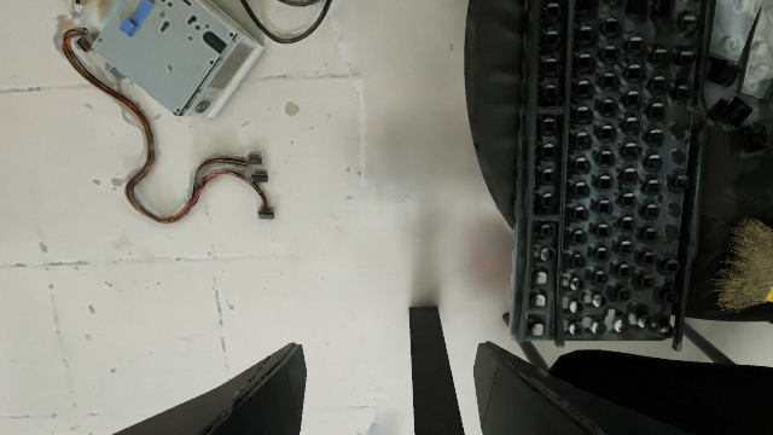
Which way should the end effector shift to line up with the white rubber dome sheet at [734, 32], left or right?
Options: right | left
right
whats the distance to the loose black keycap at [726, 73] from the gripper fingers
Options: 77.2 centimeters | 19.2 centimeters | 38.5 centimeters
38.5 centimeters
How far away does the white rubber dome sheet at [734, 32] sit from the point where this was shot?
Options: 36.0 centimeters | 16.6 centimeters | 78.2 centimeters | 7.6 centimeters
36.0 centimeters
Please report the distance between the lens and the wooden paintbrush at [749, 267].
Options: 19.5 centimeters | 5.0 centimeters | 38.5 centimeters | 9.8 centimeters
38.5 centimeters
fingers to point [559, 206] how far
Options: 14.2 centimeters | 30.7 centimeters | 66.5 centimeters
30.7 centimeters
Which way is the wooden paintbrush, left or right of the gripper jaws?
Options: left | right
right
Is point [615, 359] to your left, gripper-wise?
Options: No | Yes
No
